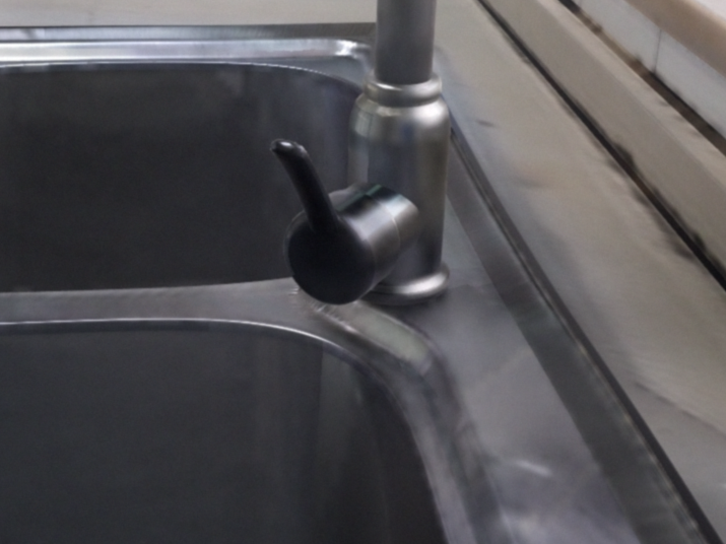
**Question:** Is point [152, 83] or is point [340, 320] the farther one from the camera?
**Answer:** Point [152, 83]

**Question:** How distant is point [413, 222] from the tap lever located at [343, 226] in metres?
**Answer:** 0.045m

**Question:** At what distance from the camera does the tap lever located at [343, 226] appear in metres?
**Answer:** 0.475m

**Question:** Tell me the distance from the viewpoint to point [635, 256]. (in metres)
**Answer:** 0.581m

**Question:** Guess how far point [661, 5] is from the lens. (in metres)
**Answer:** 0.672m

**Question:** does point [413, 222] exceed 0.27m in distance from the camera
Write 1 for yes and 0 for no.
**Answer:** 1

